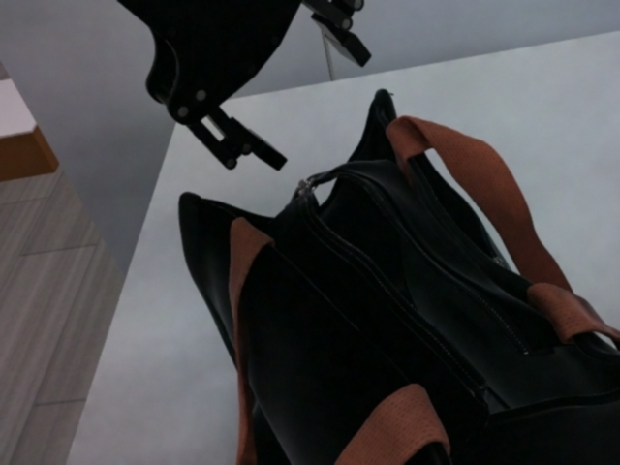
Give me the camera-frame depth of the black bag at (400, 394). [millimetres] Depth: 214 millimetres.
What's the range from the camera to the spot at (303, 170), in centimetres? Looks like 62.8 centimetres.
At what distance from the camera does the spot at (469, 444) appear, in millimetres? Roughly 221 millimetres from the viewpoint.
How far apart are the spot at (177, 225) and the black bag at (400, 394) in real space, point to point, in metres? Roughly 0.422 metres in a straight line.
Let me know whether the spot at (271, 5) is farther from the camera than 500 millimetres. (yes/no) no
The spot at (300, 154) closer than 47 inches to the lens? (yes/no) yes
